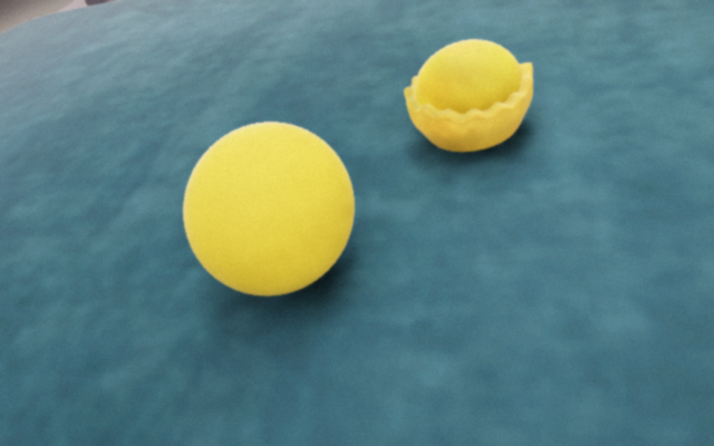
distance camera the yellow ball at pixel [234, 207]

0.158 metres.

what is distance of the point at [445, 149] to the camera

0.230 metres.

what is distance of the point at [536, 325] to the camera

0.156 metres.

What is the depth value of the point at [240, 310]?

0.188 metres.

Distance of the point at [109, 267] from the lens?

0.225 metres.

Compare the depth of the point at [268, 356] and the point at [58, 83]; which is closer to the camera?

The point at [268, 356].

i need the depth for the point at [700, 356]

0.137 metres.

